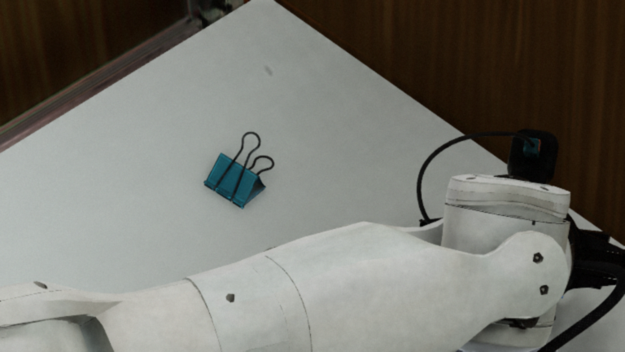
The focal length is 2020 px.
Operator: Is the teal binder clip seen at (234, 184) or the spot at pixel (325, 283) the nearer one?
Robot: spot at pixel (325, 283)
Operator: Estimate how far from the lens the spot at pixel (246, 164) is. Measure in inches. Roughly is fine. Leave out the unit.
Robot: 63
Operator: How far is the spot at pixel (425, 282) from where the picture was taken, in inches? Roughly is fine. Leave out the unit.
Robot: 45
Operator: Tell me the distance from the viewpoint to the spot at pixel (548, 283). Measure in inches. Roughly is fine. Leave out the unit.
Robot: 46
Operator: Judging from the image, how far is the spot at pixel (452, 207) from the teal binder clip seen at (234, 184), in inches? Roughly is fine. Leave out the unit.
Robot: 17
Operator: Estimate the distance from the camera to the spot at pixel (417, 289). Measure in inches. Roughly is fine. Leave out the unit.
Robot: 45
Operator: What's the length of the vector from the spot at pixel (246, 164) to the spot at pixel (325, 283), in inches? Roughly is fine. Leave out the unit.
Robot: 18
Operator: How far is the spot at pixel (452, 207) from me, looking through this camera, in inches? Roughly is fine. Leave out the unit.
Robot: 48
